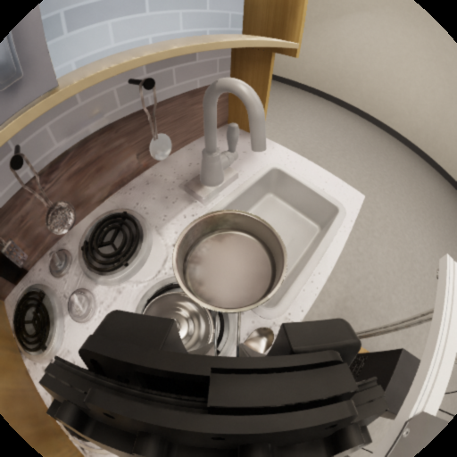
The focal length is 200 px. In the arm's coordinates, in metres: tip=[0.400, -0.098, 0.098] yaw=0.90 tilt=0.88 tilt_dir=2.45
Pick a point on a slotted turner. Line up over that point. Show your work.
Slotted turner: pixel (9, 241)
Going straight down, the gripper lands at: (224, 346)
Offset right in the picture ≈ -0.311 m
Offset up in the picture ≈ 0.064 m
Picture right, in the arm's axes = (cos(yaw), sin(yaw)) = (cos(0.90), sin(0.90)) = (0.622, 0.783)
Picture up, in the arm's axes = (-sin(yaw), cos(yaw)) = (-0.783, 0.622)
Move = offset right × picture right + offset up × picture up = -0.311 × (0.622, 0.783) + 0.064 × (-0.783, 0.622) = (-0.244, -0.204) m
Target = tip + move = (0.400, -0.098) + (-0.244, -0.204) = (0.156, -0.302) m
Distance to move = √((-0.244)² + (-0.204)²) = 0.318 m
Already lined up (within 0.02 m)? 0.318 ≥ 0.02, so no
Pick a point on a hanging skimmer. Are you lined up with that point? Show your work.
Hanging skimmer: pixel (63, 231)
Going straight down, the gripper lands at: (224, 346)
Offset right in the picture ≈ -0.244 m
Offset up in the picture ≈ 0.113 m
Picture right, in the arm's axes = (cos(yaw), sin(yaw)) = (cos(0.90), sin(0.90)) = (0.622, 0.783)
Picture up, in the arm's axes = (-sin(yaw), cos(yaw)) = (-0.783, 0.622)
Move = offset right × picture right + offset up × picture up = -0.244 × (0.622, 0.783) + 0.113 × (-0.783, 0.622) = (-0.240, -0.121) m
Target = tip + move = (0.400, -0.098) + (-0.240, -0.121) = (0.160, -0.219) m
Distance to move = √((-0.240)² + (-0.121)²) = 0.269 m
Lined up (within 0.02 m)? 0.269 ≥ 0.02, so no
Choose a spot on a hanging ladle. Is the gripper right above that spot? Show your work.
Hanging ladle: pixel (160, 148)
Going straight down, the gripper lands at: (224, 346)
Offset right in the picture ≈ -0.127 m
Offset up in the picture ≈ 0.285 m
Picture right, in the arm's axes = (cos(yaw), sin(yaw)) = (cos(0.90), sin(0.90)) = (0.622, 0.783)
Picture up, in the arm's axes = (-sin(yaw), cos(yaw)) = (-0.783, 0.622)
Move = offset right × picture right + offset up × picture up = -0.127 × (0.622, 0.783) + 0.285 × (-0.783, 0.622) = (-0.302, 0.078) m
Target = tip + move = (0.400, -0.098) + (-0.302, 0.078) = (0.098, -0.020) m
Distance to move = √((-0.302)² + 0.078²) = 0.312 m
Lined up (within 0.02 m)? 0.312 ≥ 0.02, so no
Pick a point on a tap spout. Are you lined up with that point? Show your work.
Tap spout: pixel (258, 129)
Going straight down, the gripper lands at: (224, 346)
Offset right in the picture ≈ 0.025 m
Offset up in the picture ≈ 0.206 m
Picture right, in the arm's axes = (cos(yaw), sin(yaw)) = (cos(0.90), sin(0.90)) = (0.622, 0.783)
Picture up, in the arm's axes = (-sin(yaw), cos(yaw)) = (-0.783, 0.622)
Move = offset right × picture right + offset up × picture up = 0.025 × (0.622, 0.783) + 0.206 × (-0.783, 0.622) = (-0.146, 0.148) m
Target = tip + move = (0.400, -0.098) + (-0.146, 0.148) = (0.254, 0.050) m
Distance to move = √((-0.146)² + 0.148²) = 0.208 m
Lined up (within 0.02 m)? 0.208 ≥ 0.02, so no
